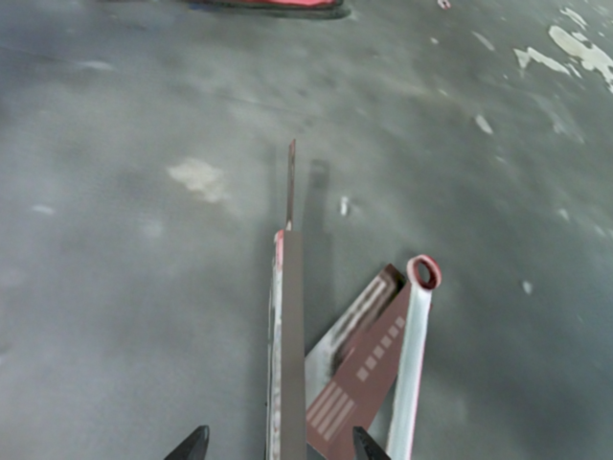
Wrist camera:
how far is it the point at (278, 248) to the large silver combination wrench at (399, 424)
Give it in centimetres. About 11.3 centimetres.
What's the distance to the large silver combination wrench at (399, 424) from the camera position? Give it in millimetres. Close to 157 millimetres.
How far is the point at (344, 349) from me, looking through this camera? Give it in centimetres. Estimated at 16.6 centimetres.
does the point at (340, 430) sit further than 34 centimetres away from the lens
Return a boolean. false
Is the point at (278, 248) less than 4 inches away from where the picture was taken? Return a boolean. false
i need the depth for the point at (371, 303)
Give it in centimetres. Roughly 18.3 centimetres.
